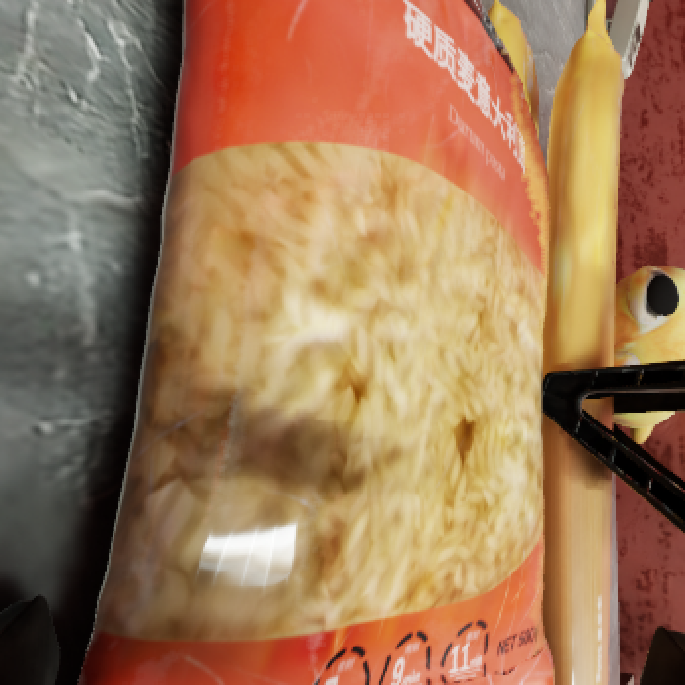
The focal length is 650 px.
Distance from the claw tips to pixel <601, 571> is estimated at 16.0 centimetres.
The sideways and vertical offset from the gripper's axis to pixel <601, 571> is 8.1 centimetres to the right and 8.7 centimetres down.
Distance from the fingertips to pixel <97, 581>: 4.5 centimetres.
